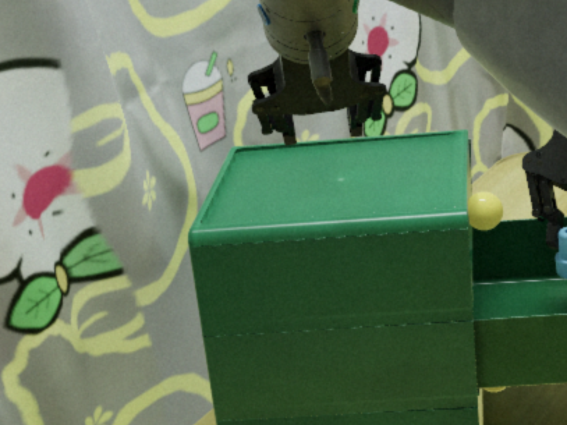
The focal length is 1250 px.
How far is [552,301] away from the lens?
107.8 centimetres

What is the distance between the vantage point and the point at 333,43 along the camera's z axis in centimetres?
73.5

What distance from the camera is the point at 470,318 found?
0.94 metres

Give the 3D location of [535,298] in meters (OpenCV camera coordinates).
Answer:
(0.221, 0.076, 1.087)

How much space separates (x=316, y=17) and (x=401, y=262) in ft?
0.90

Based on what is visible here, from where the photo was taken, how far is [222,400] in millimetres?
993

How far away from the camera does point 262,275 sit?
94.6cm

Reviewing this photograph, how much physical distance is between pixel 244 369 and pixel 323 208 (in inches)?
5.53

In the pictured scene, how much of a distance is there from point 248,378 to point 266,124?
0.22 m

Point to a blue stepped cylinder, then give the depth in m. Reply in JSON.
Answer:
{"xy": [566, 269], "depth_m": 0.997}

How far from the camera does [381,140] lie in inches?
42.68

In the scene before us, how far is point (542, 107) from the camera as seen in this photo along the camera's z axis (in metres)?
0.49

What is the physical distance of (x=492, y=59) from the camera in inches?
19.79

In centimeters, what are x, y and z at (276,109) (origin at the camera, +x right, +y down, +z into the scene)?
(-0.4, -6.8, 83.3)
